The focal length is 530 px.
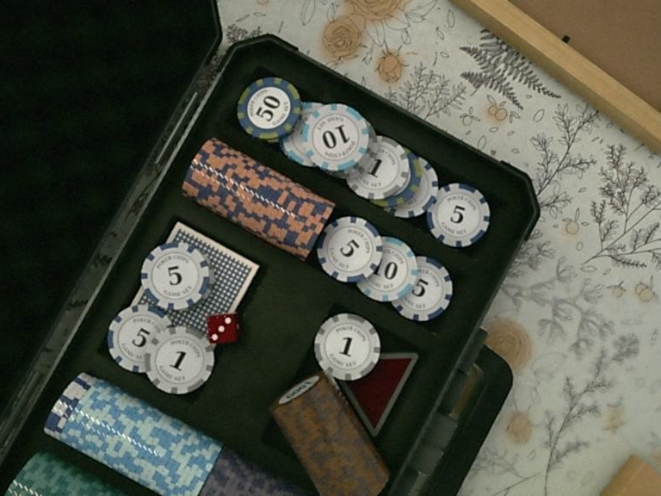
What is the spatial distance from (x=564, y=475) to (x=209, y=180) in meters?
0.308

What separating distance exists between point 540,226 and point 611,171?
0.210 feet

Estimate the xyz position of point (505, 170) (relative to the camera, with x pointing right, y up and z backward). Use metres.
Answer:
(0.104, 0.046, -0.316)

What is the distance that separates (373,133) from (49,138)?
7.10 inches

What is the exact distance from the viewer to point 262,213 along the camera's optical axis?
0.978ft

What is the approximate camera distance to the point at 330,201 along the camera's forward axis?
1.024ft

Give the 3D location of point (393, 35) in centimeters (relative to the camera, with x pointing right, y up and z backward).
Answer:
(4.4, 14.9, -37.0)

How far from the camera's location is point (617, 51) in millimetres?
365

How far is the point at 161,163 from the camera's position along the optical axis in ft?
0.998

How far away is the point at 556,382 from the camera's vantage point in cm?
36.6

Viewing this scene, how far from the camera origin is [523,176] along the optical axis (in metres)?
0.316

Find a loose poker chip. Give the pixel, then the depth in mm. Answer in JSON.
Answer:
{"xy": [323, 133], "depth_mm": 312}

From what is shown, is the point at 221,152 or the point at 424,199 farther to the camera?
the point at 424,199

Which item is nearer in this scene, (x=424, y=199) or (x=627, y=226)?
(x=424, y=199)

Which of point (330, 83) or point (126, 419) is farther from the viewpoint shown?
point (330, 83)

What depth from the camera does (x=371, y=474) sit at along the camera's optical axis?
28.2cm

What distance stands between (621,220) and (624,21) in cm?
13.8

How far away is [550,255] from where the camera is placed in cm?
37.0
